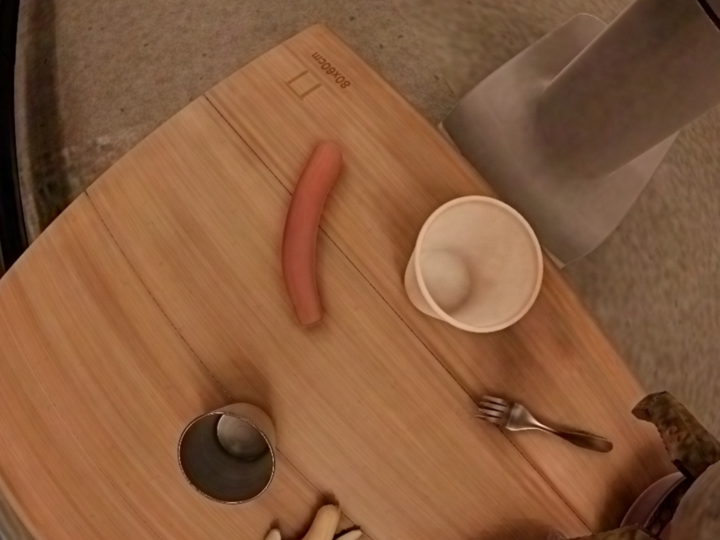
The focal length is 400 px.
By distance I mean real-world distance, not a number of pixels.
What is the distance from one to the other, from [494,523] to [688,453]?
0.717 ft

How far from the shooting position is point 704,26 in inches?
9.11

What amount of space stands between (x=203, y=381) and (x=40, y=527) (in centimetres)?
26.7

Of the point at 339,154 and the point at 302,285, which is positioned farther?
the point at 339,154

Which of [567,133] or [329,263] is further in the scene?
[567,133]

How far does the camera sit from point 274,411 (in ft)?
1.016

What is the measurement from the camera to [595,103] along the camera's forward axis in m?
0.421

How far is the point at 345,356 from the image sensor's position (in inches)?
12.70

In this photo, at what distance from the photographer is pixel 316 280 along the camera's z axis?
1.081ft

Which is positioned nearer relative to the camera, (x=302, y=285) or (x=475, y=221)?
(x=475, y=221)

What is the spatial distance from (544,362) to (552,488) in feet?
0.429

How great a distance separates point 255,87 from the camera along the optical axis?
350 millimetres

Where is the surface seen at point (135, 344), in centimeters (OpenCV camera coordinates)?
(-19.2, 6.4, 30.5)

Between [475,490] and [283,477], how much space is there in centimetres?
17.0

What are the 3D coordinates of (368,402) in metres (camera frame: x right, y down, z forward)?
(0.007, 0.109, 0.319)

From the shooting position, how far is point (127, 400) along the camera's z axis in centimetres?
29.6

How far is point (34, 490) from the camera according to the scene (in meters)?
0.267
